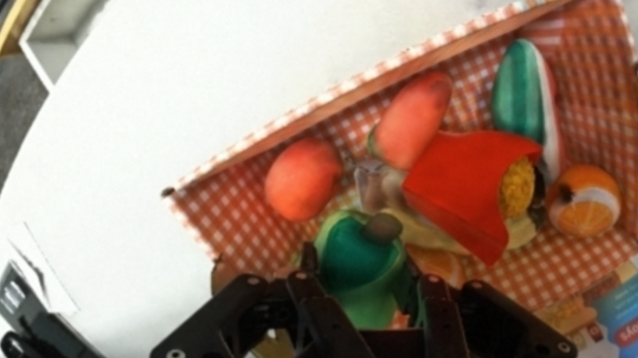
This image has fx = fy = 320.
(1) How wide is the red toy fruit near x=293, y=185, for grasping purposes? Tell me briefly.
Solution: Something like 5.5 cm.
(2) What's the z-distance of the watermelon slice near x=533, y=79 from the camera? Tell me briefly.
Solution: Roughly 13.2 cm from the viewpoint.
